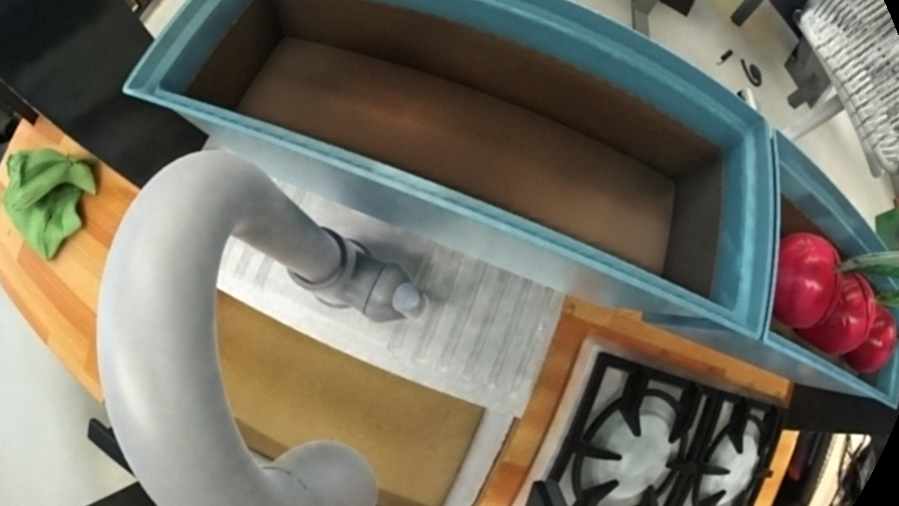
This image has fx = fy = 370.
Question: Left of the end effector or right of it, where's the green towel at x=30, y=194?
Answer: Left.

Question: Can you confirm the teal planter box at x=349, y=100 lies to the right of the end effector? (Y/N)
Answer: N.

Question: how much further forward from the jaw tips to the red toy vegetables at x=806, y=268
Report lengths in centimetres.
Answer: 0.6 cm.

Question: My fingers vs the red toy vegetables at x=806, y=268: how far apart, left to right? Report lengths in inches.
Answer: 7.6 in right.

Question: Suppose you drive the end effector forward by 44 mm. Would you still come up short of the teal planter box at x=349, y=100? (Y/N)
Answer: Y.

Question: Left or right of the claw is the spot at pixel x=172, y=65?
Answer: Left.

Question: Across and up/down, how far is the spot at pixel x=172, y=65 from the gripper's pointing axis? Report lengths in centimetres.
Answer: 9.4 cm left, then 14.5 cm up.

